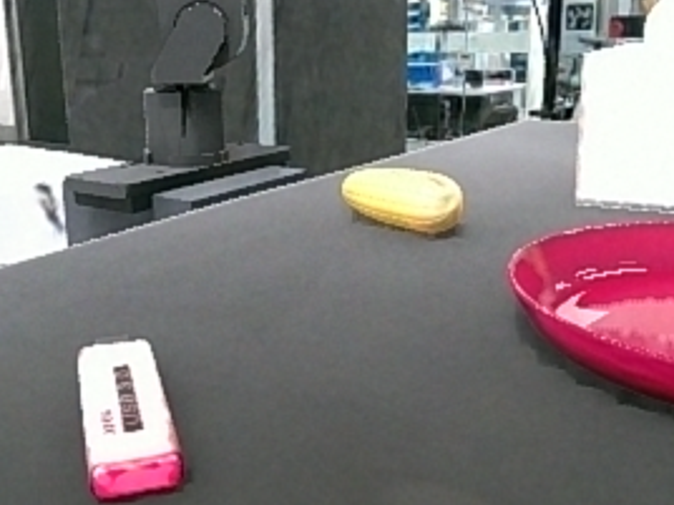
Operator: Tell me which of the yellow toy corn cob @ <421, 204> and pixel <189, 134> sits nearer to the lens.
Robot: the yellow toy corn cob @ <421, 204>
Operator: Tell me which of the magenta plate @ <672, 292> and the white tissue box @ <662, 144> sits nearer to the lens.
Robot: the magenta plate
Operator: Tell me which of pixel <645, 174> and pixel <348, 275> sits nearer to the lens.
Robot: pixel <348, 275>
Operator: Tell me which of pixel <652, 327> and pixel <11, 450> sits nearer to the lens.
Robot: pixel <11, 450>
